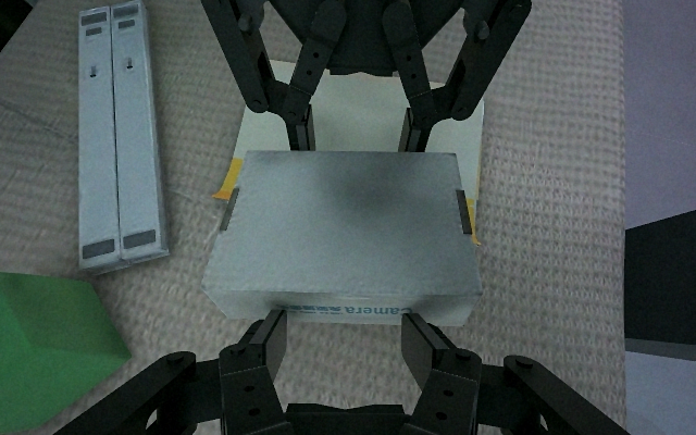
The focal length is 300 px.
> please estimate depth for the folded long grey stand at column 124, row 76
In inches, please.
~10.6 inches.
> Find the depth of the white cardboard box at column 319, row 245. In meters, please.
~0.149 meters.
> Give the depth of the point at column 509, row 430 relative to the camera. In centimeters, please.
~9.7 centimeters.
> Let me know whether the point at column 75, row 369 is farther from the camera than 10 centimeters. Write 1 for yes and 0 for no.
1
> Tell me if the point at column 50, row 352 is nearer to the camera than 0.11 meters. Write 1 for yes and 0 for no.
0
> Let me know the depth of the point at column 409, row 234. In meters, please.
~0.152 meters.
